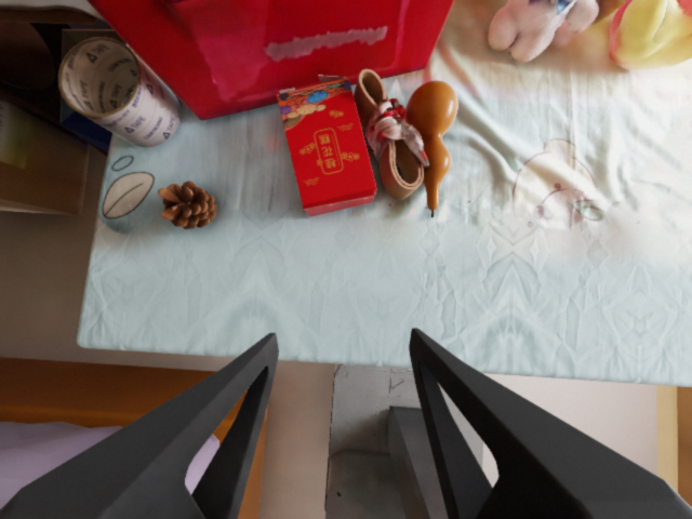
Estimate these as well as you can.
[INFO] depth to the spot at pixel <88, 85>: 23.1 cm
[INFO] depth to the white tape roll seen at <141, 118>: 22.5 cm
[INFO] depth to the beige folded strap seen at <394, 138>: 21.4 cm
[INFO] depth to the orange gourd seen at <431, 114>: 21.6 cm
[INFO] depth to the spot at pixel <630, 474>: 3.8 cm
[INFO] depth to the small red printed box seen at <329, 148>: 21.9 cm
